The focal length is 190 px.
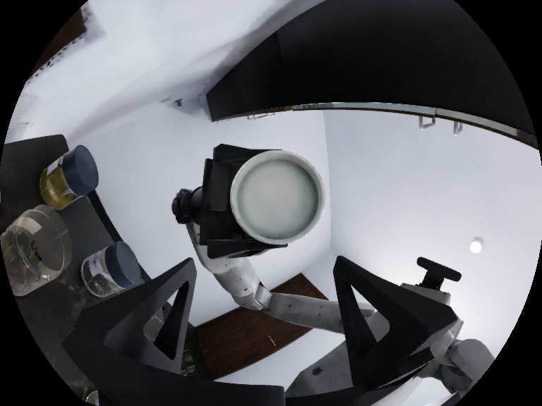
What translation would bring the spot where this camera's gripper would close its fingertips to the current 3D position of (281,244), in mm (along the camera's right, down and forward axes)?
(12, -7, 35)

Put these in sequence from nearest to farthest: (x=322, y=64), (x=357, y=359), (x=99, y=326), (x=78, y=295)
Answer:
(x=99, y=326), (x=357, y=359), (x=78, y=295), (x=322, y=64)

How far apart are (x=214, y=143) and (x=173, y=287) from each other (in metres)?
1.856

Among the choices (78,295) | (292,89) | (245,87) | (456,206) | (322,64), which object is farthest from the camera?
(456,206)

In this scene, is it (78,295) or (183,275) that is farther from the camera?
(78,295)

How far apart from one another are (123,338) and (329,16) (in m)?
0.591

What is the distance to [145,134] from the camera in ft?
4.516

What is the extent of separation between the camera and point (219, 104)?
1.258 meters

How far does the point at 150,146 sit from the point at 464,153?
274.7 centimetres

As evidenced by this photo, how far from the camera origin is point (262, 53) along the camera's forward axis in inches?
22.57

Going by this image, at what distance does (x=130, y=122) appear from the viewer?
1.258m

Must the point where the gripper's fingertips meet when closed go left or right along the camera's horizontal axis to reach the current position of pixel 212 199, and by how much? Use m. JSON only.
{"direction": "left", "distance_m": 0.057}

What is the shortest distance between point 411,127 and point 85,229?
7.007ft

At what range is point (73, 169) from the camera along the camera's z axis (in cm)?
17.2

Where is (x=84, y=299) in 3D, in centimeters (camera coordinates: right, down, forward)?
(-32.7, 17.0, 18.0)

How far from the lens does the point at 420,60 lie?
19.1 centimetres

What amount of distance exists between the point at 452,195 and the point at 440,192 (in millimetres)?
132

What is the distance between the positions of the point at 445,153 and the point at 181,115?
240.5 cm

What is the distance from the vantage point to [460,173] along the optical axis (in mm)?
1009

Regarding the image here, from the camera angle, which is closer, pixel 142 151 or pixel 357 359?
pixel 357 359

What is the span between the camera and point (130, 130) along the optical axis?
1282 millimetres

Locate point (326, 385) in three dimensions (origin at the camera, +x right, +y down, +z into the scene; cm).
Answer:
(12.1, 39.8, 26.0)

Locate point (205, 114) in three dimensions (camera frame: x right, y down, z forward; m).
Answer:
(-0.631, -0.847, 1.590)

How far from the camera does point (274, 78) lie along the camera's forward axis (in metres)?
0.594

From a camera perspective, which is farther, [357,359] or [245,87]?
[245,87]

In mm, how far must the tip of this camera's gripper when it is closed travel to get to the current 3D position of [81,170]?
327

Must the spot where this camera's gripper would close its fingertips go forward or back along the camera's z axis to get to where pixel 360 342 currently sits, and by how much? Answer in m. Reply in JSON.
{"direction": "back", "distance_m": 0.037}
